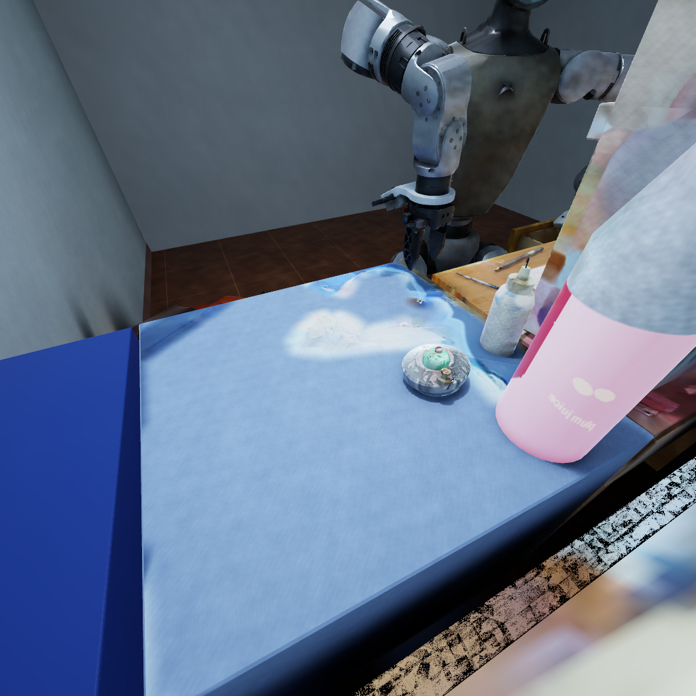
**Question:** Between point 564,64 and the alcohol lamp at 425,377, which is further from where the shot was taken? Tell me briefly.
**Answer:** Farther: point 564,64

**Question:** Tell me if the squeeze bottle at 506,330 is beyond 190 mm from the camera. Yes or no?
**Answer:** yes

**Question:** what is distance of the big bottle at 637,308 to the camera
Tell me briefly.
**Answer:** Estimated at 195 mm.

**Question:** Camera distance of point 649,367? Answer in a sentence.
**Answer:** The depth is 213 mm.

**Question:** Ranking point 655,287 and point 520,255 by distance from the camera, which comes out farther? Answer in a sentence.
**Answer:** The more distant is point 520,255.

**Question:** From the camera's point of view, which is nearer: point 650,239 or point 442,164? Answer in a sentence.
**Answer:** Point 650,239 is in front.

